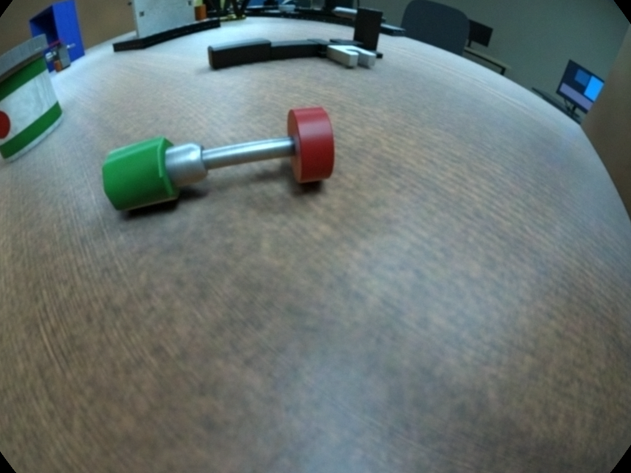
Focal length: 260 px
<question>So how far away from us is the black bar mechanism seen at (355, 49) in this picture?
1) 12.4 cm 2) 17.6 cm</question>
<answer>2</answer>
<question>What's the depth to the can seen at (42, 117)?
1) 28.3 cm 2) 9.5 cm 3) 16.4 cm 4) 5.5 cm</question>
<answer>2</answer>
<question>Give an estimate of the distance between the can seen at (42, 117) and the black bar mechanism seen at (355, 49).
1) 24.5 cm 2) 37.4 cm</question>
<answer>1</answer>
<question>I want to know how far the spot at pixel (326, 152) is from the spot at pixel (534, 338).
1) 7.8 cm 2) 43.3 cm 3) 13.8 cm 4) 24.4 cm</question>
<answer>1</answer>
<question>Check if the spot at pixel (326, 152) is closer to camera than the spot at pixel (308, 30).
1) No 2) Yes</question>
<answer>2</answer>
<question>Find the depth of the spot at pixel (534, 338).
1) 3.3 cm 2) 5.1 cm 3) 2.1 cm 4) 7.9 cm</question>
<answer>2</answer>
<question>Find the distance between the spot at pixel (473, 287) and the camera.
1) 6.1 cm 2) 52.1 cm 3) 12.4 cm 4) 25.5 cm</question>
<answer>1</answer>
